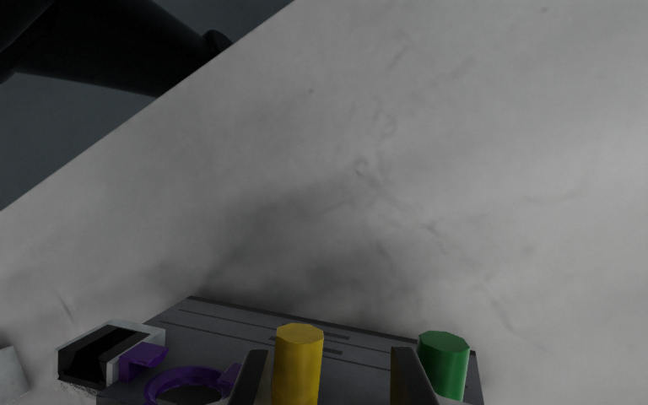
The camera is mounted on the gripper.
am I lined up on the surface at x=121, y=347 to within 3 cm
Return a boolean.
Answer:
false
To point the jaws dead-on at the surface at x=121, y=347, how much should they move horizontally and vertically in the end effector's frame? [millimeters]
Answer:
83 to the left and 13 down
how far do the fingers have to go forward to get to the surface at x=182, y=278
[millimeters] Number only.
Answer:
138
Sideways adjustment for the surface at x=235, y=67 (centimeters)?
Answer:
4.9 to the left
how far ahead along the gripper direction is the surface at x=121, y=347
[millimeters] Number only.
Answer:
50
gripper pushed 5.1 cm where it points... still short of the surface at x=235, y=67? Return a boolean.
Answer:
true
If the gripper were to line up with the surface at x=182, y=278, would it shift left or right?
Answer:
left
